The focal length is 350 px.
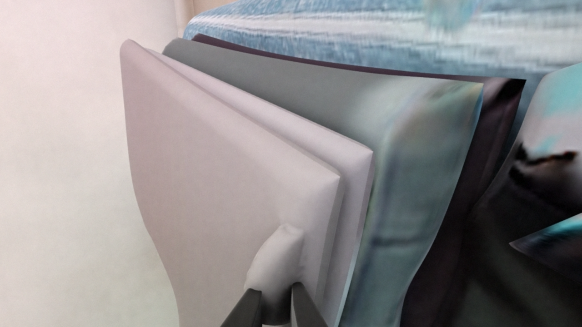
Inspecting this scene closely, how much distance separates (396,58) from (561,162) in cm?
11.4

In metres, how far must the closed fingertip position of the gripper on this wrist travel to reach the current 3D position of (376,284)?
0.056

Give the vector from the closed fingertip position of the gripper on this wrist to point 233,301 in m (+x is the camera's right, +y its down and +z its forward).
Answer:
(-0.021, 0.020, 0.045)

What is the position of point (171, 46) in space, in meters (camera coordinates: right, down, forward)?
(-0.098, -0.096, 0.285)

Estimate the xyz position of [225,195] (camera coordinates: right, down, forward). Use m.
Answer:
(-0.027, 0.013, 0.143)

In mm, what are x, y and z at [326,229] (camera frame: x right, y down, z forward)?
(10, 20, 104)

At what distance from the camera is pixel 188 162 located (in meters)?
0.172

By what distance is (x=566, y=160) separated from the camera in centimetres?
11.5

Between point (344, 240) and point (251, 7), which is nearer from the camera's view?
point (344, 240)

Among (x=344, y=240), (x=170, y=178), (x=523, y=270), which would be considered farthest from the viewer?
(x=170, y=178)

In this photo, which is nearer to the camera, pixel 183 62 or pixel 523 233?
pixel 523 233

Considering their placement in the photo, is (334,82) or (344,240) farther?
(334,82)

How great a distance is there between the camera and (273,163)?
11.1 cm

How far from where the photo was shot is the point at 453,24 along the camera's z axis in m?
0.176

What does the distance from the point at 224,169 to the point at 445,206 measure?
3.55 inches

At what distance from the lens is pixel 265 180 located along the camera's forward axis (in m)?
0.114

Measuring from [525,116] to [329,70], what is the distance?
0.080 metres

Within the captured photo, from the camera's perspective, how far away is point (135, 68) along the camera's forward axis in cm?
23.2

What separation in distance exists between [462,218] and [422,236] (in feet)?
0.110

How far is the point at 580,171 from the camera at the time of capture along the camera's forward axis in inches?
4.42

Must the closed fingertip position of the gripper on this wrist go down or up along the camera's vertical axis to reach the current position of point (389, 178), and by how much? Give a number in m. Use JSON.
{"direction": "up", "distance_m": 0.037}

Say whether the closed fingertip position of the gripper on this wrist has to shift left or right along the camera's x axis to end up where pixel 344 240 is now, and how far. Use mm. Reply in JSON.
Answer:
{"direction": "right", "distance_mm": 23}

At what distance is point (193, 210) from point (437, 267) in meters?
0.126

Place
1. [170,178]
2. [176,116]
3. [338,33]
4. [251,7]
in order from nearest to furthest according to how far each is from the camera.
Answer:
[176,116] → [170,178] → [338,33] → [251,7]

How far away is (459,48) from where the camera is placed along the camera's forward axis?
0.578 feet

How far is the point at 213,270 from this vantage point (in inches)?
6.65

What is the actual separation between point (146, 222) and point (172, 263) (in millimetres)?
93
